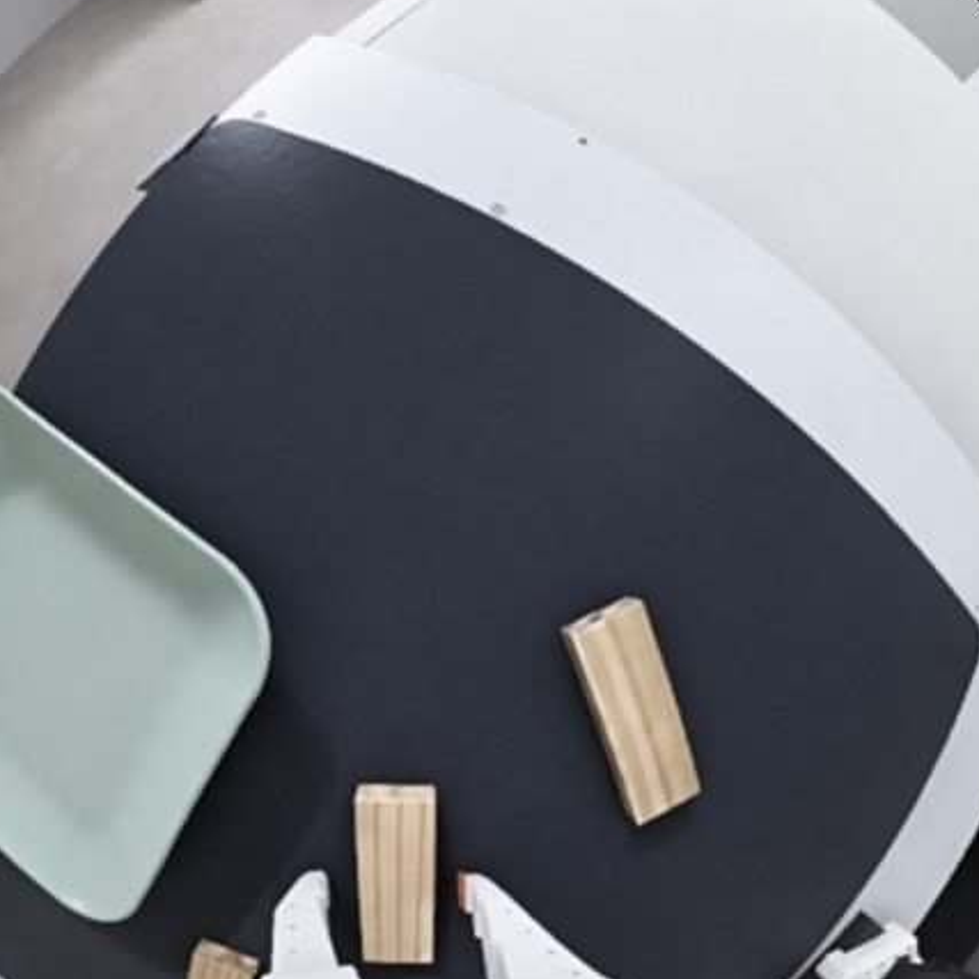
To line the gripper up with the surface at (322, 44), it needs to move four centimetres to the left.
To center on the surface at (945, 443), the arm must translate right.
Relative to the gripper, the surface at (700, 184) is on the right.
